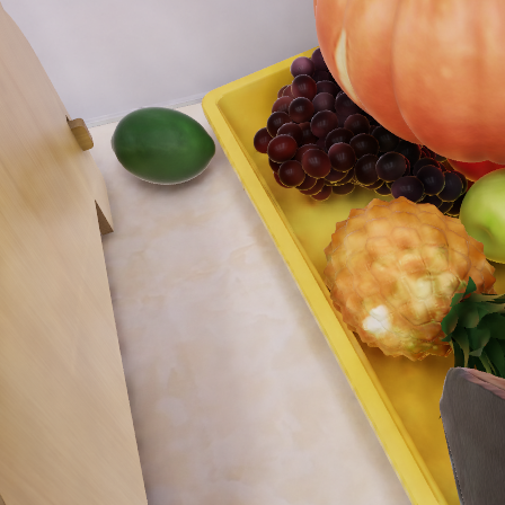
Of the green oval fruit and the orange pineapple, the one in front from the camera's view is the orange pineapple.
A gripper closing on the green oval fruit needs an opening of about 3.1 in.
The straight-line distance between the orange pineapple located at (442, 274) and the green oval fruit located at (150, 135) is 10.5 in.
